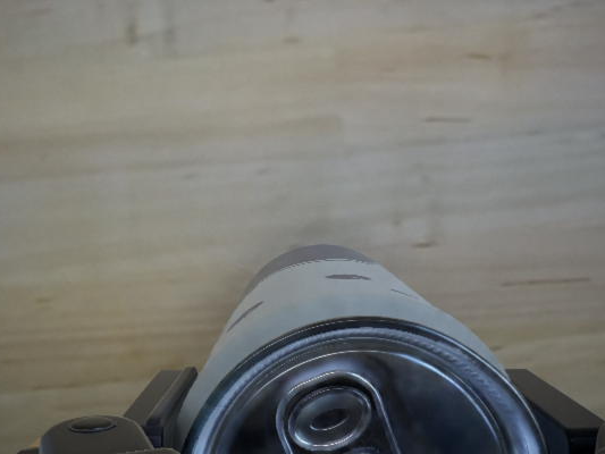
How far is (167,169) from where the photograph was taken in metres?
0.245

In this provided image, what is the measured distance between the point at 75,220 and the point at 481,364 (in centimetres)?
17.5

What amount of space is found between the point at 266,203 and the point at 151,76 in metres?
0.054

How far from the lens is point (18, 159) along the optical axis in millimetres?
245

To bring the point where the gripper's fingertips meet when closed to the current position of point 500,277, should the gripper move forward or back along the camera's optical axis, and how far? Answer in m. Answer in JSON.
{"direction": "forward", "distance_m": 0.106}

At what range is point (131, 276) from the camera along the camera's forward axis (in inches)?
9.73

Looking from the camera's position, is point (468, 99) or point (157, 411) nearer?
point (157, 411)

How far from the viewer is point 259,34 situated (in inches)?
9.57

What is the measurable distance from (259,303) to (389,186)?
0.122m

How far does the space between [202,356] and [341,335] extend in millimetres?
153

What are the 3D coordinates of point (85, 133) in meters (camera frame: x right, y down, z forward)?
(-0.068, -0.029, 0.245)

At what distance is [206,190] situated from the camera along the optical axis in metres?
0.246

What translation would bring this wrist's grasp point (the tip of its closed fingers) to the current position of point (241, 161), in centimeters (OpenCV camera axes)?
(-2.5, -5.6, 10.3)

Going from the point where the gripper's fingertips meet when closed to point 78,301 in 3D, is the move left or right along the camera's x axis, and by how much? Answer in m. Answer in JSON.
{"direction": "left", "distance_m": 0.077}

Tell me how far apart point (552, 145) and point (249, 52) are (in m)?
0.100

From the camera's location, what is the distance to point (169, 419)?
10.7cm

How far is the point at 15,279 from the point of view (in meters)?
0.247

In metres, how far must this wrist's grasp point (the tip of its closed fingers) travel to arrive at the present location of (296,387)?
0.043

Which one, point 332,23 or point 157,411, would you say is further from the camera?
point 332,23

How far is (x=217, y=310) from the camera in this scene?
0.813 feet

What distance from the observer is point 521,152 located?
24.5 cm

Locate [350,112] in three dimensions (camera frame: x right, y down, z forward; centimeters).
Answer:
(1.5, -3.6, 24.5)

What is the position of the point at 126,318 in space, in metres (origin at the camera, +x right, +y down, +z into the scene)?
(-0.056, 0.029, 0.248)

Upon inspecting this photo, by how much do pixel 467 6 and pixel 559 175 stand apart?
0.198ft

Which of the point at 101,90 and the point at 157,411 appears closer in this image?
the point at 157,411
